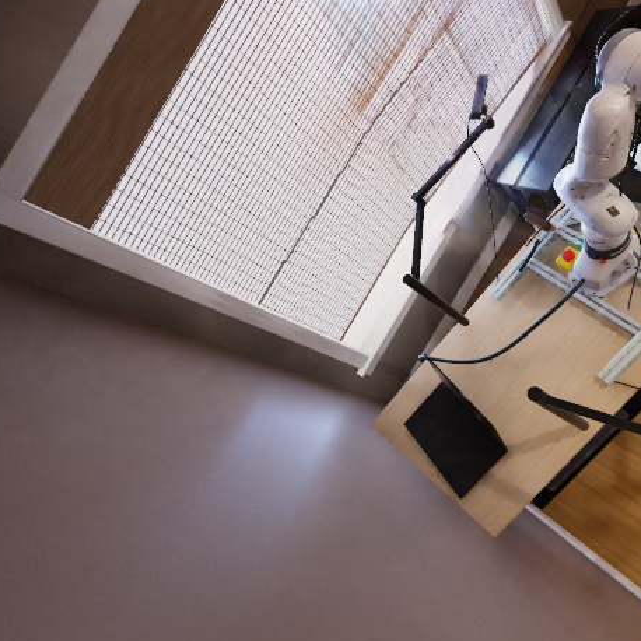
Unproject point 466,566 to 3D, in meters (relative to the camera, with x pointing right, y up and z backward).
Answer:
(0.358, -0.590, -1.015)

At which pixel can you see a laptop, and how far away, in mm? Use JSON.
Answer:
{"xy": [480, 448], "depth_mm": 1390}

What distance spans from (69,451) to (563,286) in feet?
4.579

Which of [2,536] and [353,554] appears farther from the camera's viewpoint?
[353,554]

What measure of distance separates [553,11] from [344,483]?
2338 mm

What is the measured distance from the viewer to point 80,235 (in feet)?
4.125

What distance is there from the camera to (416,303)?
2215 mm

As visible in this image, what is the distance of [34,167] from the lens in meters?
1.140

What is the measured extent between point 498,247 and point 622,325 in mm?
1318

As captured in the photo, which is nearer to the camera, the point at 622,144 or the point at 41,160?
the point at 622,144

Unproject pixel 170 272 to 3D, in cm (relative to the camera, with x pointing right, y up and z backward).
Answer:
(-48.2, 16.3, -143.3)

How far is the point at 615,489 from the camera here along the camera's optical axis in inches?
66.56

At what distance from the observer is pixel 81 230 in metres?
1.253

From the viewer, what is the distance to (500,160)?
2.133 m

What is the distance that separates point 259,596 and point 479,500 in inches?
38.69

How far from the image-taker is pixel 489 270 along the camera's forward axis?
2.421 meters

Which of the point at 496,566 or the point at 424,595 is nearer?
the point at 424,595

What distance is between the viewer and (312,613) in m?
0.630
